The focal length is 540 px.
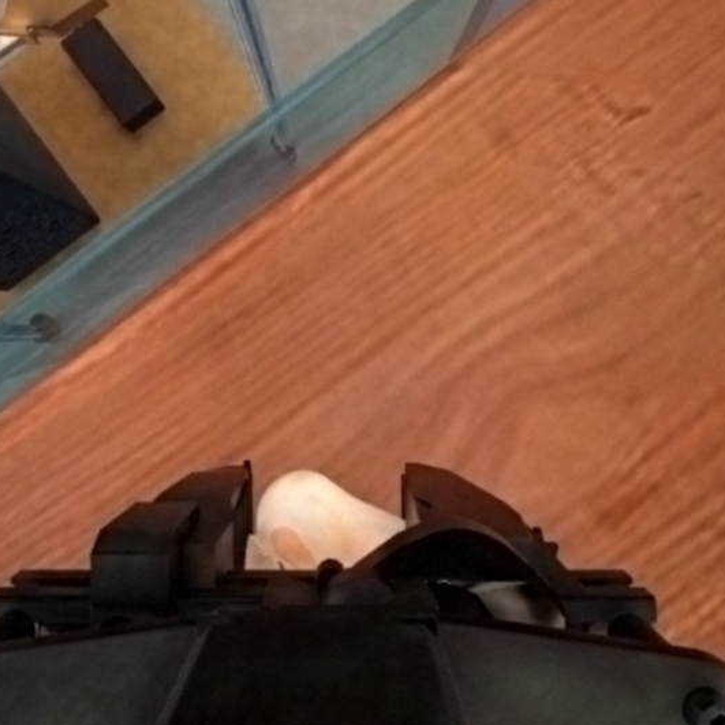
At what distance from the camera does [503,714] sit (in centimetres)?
6.8

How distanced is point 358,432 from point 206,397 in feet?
0.163

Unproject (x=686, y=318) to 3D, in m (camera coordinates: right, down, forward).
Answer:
(0.103, -0.015, 0.177)

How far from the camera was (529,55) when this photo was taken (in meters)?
0.171

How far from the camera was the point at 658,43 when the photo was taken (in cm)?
17.2

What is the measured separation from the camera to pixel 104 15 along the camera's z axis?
2.252 feet

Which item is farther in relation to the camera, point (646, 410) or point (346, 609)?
point (646, 410)

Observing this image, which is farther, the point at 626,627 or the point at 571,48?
the point at 571,48

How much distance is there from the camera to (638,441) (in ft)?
0.587

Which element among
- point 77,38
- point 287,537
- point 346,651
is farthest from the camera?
point 77,38

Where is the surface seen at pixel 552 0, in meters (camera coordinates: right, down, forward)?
(0.062, -0.119, 0.170)

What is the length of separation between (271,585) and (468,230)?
5.19 inches

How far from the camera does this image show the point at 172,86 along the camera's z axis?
695 millimetres

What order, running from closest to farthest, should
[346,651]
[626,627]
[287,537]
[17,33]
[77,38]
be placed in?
[346,651], [626,627], [287,537], [17,33], [77,38]

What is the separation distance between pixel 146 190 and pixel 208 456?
63.7 cm

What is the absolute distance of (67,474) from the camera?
0.568 ft

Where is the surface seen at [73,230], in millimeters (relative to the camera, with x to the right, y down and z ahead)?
(-372, -171, 666)

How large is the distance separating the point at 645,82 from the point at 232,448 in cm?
17.9

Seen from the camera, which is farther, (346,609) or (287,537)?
(287,537)

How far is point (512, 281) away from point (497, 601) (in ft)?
0.389

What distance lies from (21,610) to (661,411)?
0.176m

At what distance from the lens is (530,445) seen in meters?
0.178

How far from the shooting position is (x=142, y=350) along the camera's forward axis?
172 mm
